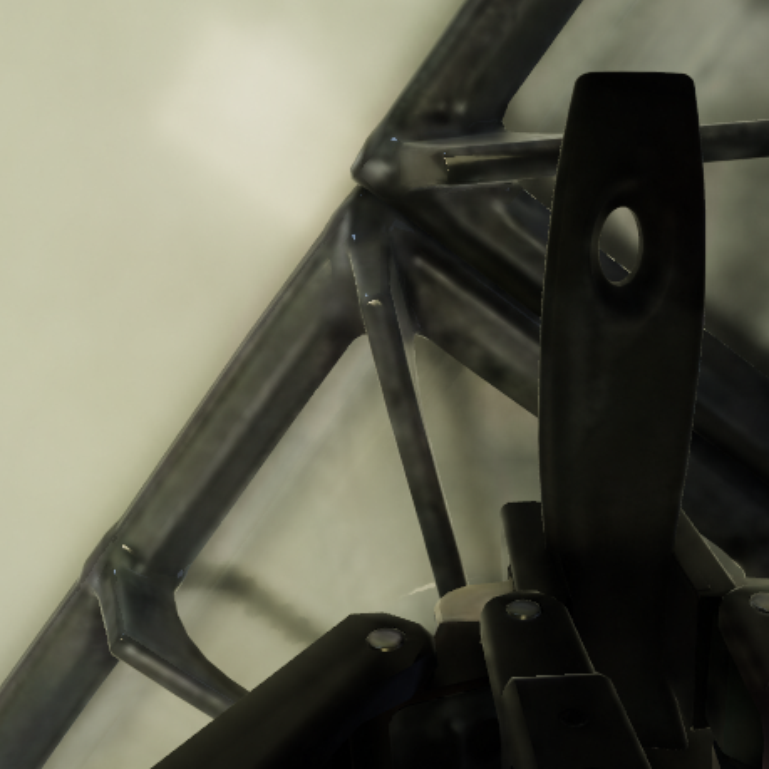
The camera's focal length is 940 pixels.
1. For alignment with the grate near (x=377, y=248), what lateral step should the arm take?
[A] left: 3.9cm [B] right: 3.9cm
A
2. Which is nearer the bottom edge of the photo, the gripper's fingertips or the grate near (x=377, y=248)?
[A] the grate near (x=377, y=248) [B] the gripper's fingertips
B
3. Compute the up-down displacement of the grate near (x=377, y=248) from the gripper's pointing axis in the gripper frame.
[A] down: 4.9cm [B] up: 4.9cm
B
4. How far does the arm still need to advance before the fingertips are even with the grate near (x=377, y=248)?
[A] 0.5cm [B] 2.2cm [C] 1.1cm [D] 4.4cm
D
